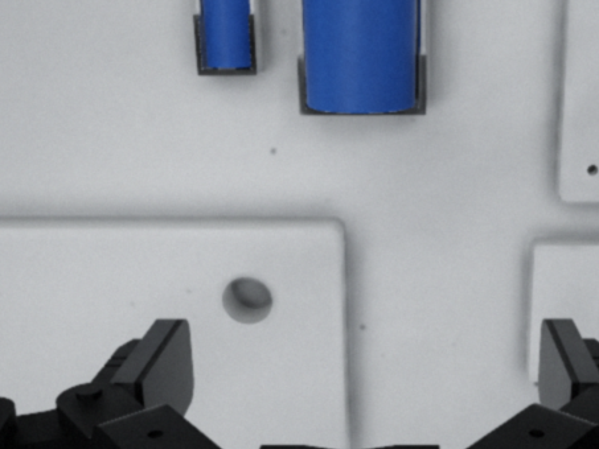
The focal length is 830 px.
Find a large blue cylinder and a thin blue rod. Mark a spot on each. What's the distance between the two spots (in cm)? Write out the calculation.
Large blue cylinder: at (337, 13), depth ≈ 23.2 cm
Thin blue rod: at (232, 20), depth ≈ 25.0 cm
Difference across the image ≈ 3.3 cm
Depth difference = 25.0 - 23.2 = 1.8 cm
Distance = sqrt(difference across the image^2 + depth difference^2) = sqrt(3.3^2 + 1.8^2) = 3.8 cm
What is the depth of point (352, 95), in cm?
23.8
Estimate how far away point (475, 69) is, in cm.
26.7
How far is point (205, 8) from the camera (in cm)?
25.2
